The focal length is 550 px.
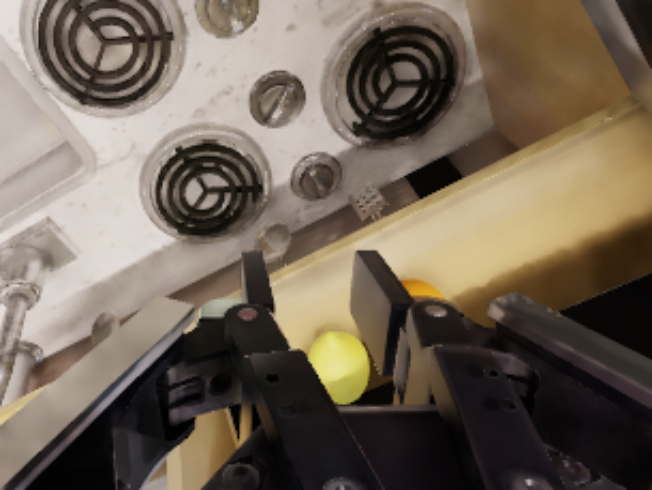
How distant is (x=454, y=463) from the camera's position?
0.090 metres

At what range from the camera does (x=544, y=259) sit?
37.3 cm

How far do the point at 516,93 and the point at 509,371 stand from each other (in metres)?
0.427

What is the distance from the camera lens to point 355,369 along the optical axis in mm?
339

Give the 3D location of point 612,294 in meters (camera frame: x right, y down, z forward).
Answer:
(0.178, 0.035, 0.406)

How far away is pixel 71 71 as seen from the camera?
0.431 m

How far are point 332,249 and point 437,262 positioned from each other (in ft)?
0.218

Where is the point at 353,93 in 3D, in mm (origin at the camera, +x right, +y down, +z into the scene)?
(14, -135, 519)

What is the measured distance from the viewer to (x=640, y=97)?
31.6 cm

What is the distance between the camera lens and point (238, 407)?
12.5 centimetres

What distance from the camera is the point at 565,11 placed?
381 mm

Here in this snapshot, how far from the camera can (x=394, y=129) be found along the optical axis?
0.567 meters

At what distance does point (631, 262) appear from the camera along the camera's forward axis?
1.298 ft

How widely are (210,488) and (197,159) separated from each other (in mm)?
462

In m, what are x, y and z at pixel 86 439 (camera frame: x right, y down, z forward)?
(-0.040, 0.032, 0.083)

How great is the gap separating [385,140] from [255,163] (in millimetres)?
130
